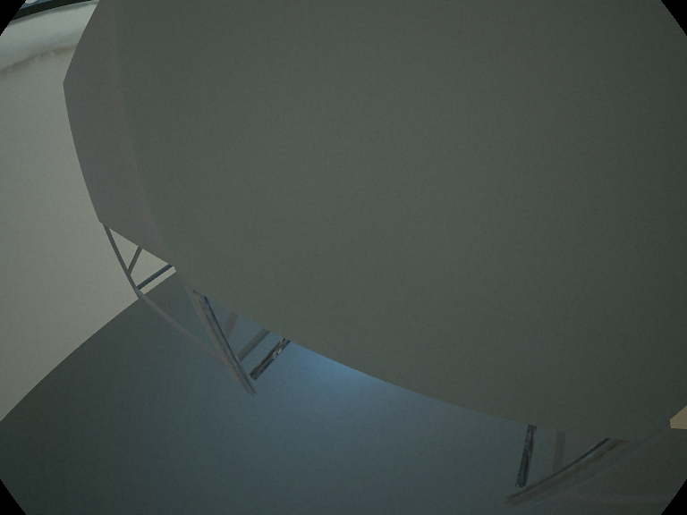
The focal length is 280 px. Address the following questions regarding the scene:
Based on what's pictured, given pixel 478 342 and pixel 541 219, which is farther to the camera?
pixel 478 342

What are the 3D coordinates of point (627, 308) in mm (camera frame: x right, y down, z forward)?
(313, 56, 193)

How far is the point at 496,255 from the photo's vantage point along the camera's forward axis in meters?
0.261

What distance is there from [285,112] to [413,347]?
1.200 ft

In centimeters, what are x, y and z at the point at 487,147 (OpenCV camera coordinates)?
(12.8, -9.8, 21.4)

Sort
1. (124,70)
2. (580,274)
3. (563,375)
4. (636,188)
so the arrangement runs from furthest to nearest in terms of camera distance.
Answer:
(124,70) → (563,375) → (580,274) → (636,188)

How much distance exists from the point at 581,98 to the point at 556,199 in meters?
0.096

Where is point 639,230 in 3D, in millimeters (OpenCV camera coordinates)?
(279, -26, 160)

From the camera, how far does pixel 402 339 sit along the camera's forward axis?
1.313 feet

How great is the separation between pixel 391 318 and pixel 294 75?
13.30 inches

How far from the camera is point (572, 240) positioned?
8.17 inches

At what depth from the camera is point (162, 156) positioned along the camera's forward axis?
49.1cm

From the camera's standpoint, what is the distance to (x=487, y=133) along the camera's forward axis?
0.684 ft

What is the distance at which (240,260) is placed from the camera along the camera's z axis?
517 mm

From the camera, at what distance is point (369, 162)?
283 mm

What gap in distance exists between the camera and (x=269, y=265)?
1.545ft

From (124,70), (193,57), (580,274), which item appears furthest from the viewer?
(124,70)

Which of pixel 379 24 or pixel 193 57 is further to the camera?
pixel 193 57

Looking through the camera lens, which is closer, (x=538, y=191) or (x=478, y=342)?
(x=538, y=191)

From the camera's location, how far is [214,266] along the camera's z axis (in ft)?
1.958

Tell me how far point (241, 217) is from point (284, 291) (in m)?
0.150

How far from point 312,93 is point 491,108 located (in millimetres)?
185

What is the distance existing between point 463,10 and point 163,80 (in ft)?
1.655
